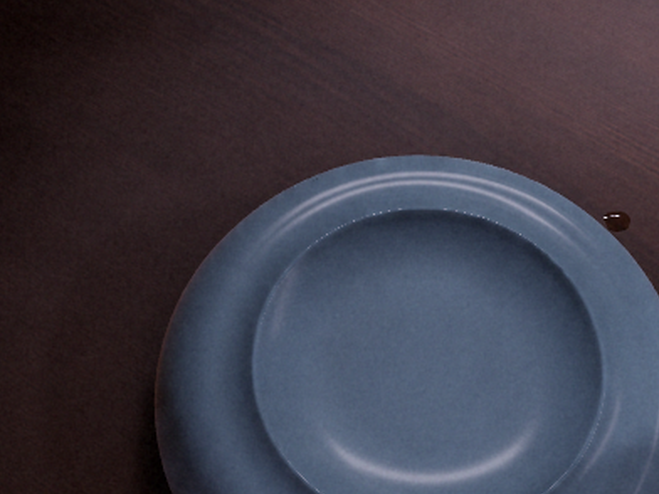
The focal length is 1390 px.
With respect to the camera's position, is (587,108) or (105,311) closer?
(105,311)

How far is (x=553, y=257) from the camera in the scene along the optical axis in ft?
1.55

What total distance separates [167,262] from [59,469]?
0.09m

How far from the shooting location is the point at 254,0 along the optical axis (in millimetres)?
594

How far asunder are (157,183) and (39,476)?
127 millimetres

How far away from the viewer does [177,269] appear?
0.52m

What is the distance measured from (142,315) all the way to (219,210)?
0.177 ft

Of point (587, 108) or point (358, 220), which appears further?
point (587, 108)

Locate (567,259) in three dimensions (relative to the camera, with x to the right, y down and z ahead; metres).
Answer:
(0.081, 0.004, 0.474)

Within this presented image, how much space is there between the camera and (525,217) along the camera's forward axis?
48.1cm

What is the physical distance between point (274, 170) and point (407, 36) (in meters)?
0.09

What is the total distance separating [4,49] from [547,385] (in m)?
0.27

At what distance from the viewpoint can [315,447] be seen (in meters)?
0.44

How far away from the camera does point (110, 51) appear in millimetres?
575

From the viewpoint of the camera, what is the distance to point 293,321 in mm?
463

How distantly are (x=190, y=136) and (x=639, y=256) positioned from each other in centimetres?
18.2

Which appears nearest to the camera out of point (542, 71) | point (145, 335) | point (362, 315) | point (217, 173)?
point (362, 315)

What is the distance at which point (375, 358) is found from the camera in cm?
45.6

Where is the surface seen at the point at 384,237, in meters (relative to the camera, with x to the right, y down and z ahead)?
(0.019, -0.003, 0.478)

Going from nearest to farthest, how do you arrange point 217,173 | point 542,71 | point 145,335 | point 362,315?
point 362,315 → point 145,335 → point 217,173 → point 542,71

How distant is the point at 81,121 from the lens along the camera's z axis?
55.4cm

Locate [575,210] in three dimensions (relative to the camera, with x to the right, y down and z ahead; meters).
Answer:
(0.087, -0.013, 0.486)

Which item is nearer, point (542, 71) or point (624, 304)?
point (624, 304)
